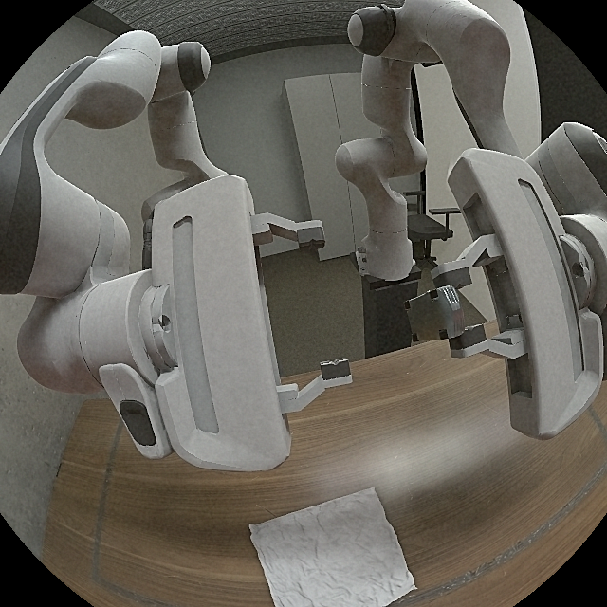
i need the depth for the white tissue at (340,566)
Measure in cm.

21.3 centimetres

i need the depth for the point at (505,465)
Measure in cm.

26.2 centimetres

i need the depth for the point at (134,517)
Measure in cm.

28.0 centimetres

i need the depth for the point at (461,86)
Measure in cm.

19.5 centimetres

